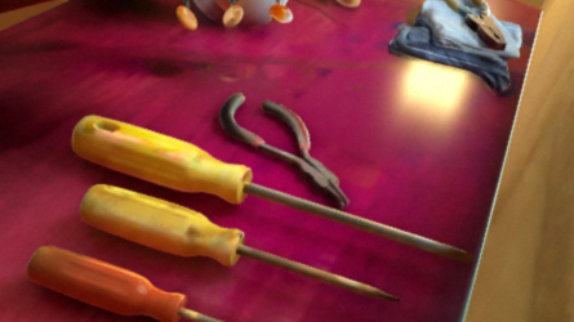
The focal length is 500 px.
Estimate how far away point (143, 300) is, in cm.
25.3
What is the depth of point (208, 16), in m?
0.491
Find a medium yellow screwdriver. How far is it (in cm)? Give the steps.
Position in the image: (159, 232)
Endpoints: (82, 199), (386, 300)
Size in the image = √((386 - 82)² + (300 - 199)²) = 320 px
True size ≈ 18.0 cm
Distance = focal length · true size / size in the image = 500 · 18.0 / 320 = 28.1 cm
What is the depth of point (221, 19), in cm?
48.4
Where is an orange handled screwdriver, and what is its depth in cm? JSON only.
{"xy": [102, 291], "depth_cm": 24.9}
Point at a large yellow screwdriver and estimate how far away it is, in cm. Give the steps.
Position in the image: (156, 157)
Endpoints: (73, 130), (470, 262)
Size in the image = √((470 - 73)² + (262 - 130)²) = 418 px
True size ≈ 26.2 cm
Distance = focal length · true size / size in the image = 500 · 26.2 / 418 = 31.3 cm
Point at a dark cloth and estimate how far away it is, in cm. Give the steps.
Position in the image: (419, 36)
Endpoints: (403, 28), (507, 73)
Size in the image = √((507 - 403)² + (73 - 28)²) = 113 px
True size ≈ 12.2 cm
Distance = focal length · true size / size in the image = 500 · 12.2 / 113 = 54.0 cm
